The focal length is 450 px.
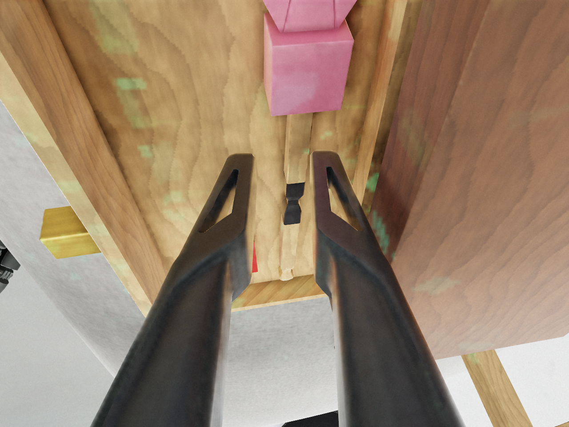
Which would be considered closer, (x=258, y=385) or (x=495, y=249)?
(x=495, y=249)

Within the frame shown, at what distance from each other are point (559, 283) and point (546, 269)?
0.014 m

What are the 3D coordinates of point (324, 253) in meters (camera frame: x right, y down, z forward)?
(0.007, 0.007, 0.077)

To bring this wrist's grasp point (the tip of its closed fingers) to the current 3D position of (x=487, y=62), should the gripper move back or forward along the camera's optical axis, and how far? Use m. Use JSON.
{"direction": "back", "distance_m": 0.039}

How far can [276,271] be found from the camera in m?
0.171

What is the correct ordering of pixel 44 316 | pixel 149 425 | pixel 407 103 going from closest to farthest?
pixel 149 425 → pixel 407 103 → pixel 44 316

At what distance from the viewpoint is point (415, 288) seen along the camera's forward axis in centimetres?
10.9

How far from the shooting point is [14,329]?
0.951 meters

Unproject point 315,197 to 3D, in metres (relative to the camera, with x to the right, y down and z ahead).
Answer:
(0.006, -0.003, 0.082)

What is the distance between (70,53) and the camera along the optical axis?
8.6cm

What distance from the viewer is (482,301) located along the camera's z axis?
125 millimetres

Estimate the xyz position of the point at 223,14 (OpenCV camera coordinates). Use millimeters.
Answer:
(-11, -37, 85)

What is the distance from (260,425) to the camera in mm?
608

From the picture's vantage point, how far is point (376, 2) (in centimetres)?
8.8

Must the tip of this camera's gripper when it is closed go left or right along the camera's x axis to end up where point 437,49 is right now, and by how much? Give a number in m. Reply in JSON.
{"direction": "right", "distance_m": 0.020}

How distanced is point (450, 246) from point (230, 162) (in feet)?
0.159

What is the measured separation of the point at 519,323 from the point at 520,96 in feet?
0.360

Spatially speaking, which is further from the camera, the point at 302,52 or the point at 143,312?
the point at 143,312

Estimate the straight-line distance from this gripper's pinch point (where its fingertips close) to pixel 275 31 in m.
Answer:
0.024

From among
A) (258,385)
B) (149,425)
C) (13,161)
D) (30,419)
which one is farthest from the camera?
(30,419)

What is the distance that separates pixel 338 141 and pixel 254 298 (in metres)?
0.078

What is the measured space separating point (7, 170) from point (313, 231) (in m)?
0.133

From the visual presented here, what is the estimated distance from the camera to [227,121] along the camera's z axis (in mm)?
106

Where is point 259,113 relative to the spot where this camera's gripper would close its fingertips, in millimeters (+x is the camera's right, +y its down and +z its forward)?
(-7, -11, 12)

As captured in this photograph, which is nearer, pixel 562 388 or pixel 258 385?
pixel 258 385

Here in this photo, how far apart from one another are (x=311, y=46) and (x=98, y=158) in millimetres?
50

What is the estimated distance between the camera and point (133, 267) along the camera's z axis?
0.368ft
